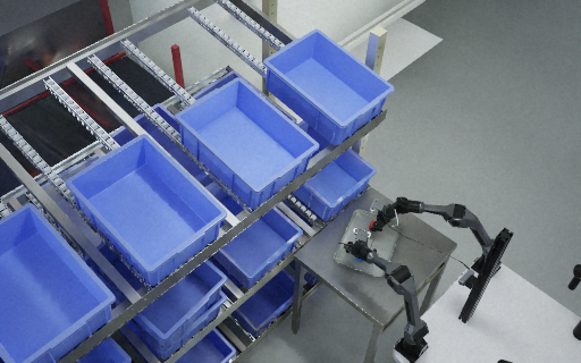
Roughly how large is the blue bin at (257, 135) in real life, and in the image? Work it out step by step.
Physical size ≈ 50.5 cm
Edge pixels: (200, 98), (290, 181)
Apparent size = √((290 - 200)² + (181 - 98)²) = 122 px
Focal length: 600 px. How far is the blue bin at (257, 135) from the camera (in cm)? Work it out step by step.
Distance from the camera = focal length × physical size / apparent size = 600 × 50.5 / 122 = 248.4 cm
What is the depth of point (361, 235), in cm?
272.8
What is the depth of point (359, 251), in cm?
257.7
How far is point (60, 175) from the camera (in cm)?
280.6
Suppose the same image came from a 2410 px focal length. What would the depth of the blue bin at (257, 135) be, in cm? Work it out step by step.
Distance from the camera = focal length × physical size / apparent size = 2410 × 50.5 / 122 = 997.6 cm
